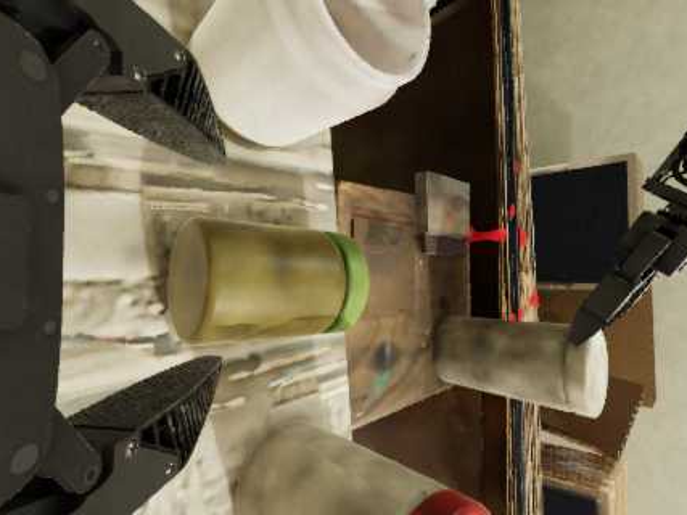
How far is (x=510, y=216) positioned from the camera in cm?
58.4

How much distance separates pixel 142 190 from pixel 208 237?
0.077m

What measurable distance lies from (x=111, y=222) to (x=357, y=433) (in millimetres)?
751

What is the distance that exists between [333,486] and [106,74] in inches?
9.31

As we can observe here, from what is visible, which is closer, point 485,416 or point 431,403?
point 485,416

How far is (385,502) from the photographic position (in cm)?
20.4

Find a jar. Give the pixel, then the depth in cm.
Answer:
(580, 387), 37.6 cm

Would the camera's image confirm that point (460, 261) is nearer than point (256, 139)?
No

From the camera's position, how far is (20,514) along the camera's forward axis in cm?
8.5

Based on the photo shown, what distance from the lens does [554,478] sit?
1.178 m

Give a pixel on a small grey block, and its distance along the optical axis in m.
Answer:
[436, 219], 0.504 m

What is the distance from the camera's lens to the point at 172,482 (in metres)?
0.261

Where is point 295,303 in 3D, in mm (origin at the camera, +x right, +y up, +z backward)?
(-30, -29, -239)

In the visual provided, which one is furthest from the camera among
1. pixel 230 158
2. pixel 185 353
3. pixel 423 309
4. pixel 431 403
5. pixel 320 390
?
pixel 431 403

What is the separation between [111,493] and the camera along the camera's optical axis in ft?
0.341

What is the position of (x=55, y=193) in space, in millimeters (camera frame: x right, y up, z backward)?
(-52, 12, -71)

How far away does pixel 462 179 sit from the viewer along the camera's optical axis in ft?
2.044

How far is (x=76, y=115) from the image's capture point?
0.233 m

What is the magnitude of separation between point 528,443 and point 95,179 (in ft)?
2.358
